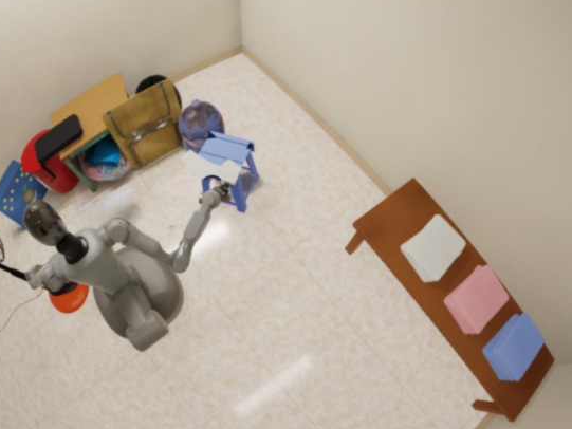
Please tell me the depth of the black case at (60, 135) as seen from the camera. Approximately 176cm.
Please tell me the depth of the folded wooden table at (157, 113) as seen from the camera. Approximately 204cm.
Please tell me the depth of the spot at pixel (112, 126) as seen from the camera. Approximately 187cm.
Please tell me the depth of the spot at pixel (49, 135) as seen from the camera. Approximately 176cm.
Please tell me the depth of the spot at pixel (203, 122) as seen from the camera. Approximately 206cm.
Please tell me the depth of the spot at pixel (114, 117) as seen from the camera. Approximately 183cm.
